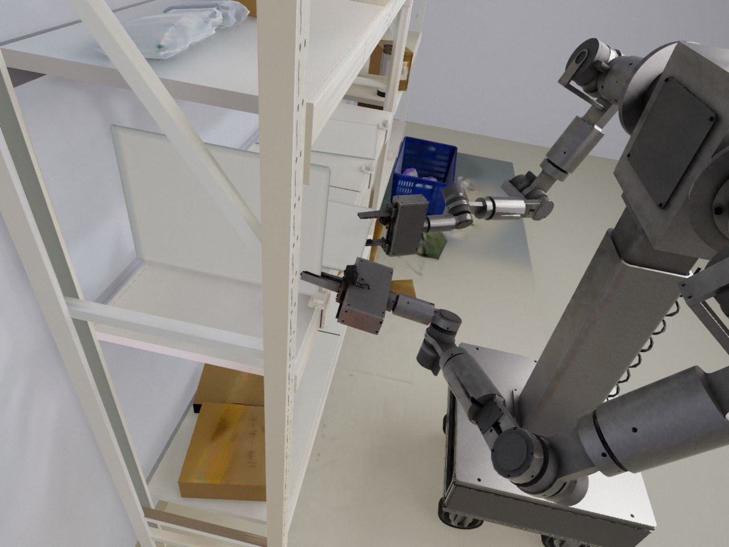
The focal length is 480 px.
Find the depth of the shelf clip at (320, 297). Give it in inches. Answer in JSON. -> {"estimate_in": 38.8}
Could you estimate how far the grey package at (166, 44) is from the camera? Give it in inches. Answer in JSON. -> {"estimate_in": 23.2}
How far is the spot at pixel (610, 273) from where the picture was taken? Give it in inches. Answer in JSON. -> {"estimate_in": 40.8}
Camera-to-spot at pixel (209, 254) range? Give it in inches. Answer in JSON. -> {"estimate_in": 38.2}
Between the shelf clip at (320, 297) and the grey package at (166, 44), what's the distance? Give it in inches. Answer in JSON. -> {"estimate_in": 21.3}
